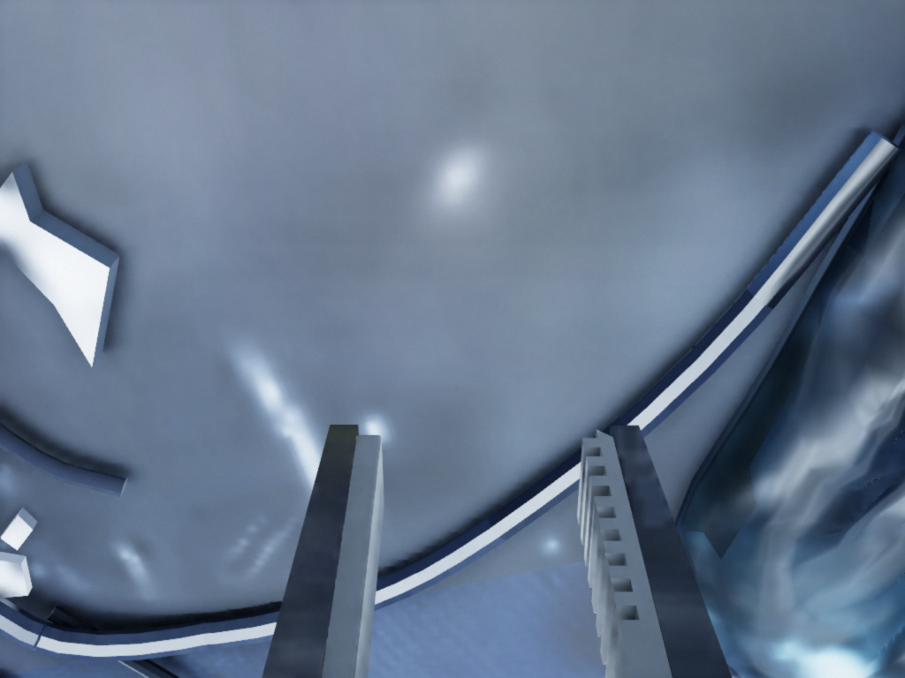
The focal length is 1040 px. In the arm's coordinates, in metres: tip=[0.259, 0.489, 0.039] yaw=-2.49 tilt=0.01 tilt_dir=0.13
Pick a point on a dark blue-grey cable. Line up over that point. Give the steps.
Dark blue-grey cable: pixel (64, 471)
Where the gripper would land: (476, 244)
Error right in the image ~ -0.085 m
Error up in the image ~ -0.049 m
Image right, in the arm's axes = (cos(yaw), sin(yaw)) = (cos(-2.49), sin(-2.49)) = (-0.795, -0.606)
Image up, in the arm's axes = (-sin(yaw), cos(yaw)) = (0.606, -0.795)
Move = error right * image right + error up * image up = -0.085 * (-0.795, -0.606) + (-0.049) * (0.606, -0.795) = (0.038, 0.090) m
Goal = tip + move = (0.259, 0.489) + (0.038, 0.090) = (0.297, 0.579) m
Distance to move = sqrt(0.038**2 + 0.090**2) = 0.098 m
Already lined up (within 0.02 m)? 0.098 >= 0.02, so no
